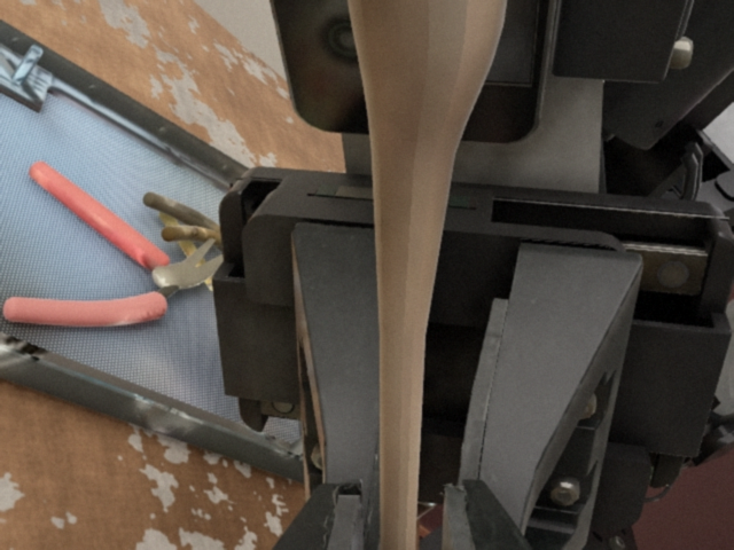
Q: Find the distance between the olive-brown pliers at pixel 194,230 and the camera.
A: 20 in
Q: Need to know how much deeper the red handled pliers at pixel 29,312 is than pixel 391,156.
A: 13 in
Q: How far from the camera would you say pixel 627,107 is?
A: 8 in
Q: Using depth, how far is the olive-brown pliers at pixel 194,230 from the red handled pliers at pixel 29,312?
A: 6 in
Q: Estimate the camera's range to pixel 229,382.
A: 7 in
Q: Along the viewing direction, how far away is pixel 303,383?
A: 6 in
